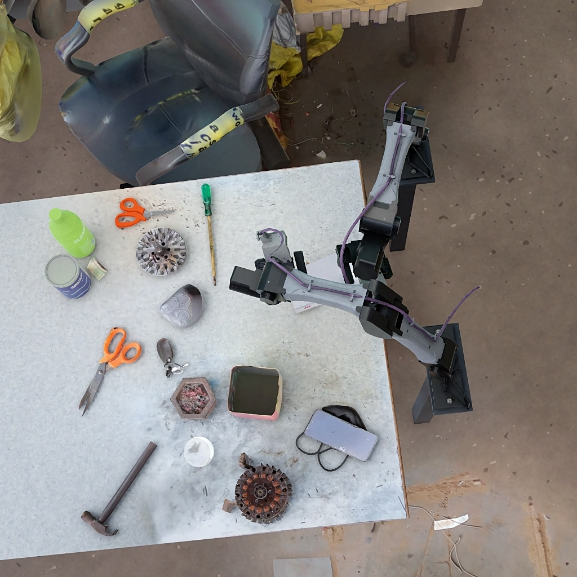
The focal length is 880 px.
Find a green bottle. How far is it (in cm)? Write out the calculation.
Location: (67, 231)
Edges: (60, 244), (85, 224)
Apparent span = sqrt((85 - 60)^2 + (244 - 224)^2) = 32 px
True span: about 8.0 cm
Distance from the camera = focal length * true span / apparent span = 880 * 8.0 / 32 = 220.0 cm
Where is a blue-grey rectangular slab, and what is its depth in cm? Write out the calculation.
Location: (360, 443)
Edges: (309, 420), (372, 449)
Apparent span = sqrt((372 - 309)^2 + (449 - 420)^2) = 69 px
True span: about 16.9 cm
Distance from the camera = focal length * true span / apparent span = 880 * 16.9 / 69 = 215.5 cm
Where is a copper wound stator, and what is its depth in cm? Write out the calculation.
Location: (261, 493)
Edges: (261, 466), (261, 520)
Apparent span = 520 - 466 = 54 px
True span: about 12.2 cm
Distance from the camera = focal length * true span / apparent span = 880 * 12.2 / 54 = 198.8 cm
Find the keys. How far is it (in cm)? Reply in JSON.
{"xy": [163, 346], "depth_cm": 225.8}
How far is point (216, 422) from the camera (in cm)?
220.5
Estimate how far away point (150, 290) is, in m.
2.317
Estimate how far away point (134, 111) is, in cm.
278.6
